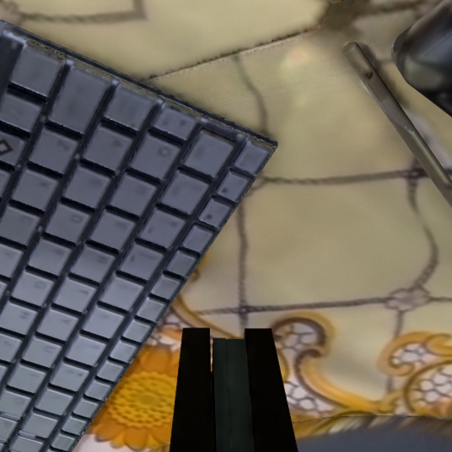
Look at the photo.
the spot at pixel <171, 298> left-right relation to gripper:
left
the grey laptop keyboard near <109, 228> L/R of the gripper:
left
the spot at pixel <335, 1> from gripper fingertips:
15.3 cm
gap fingertips the spot at pixel <352, 58>:
15.5 cm
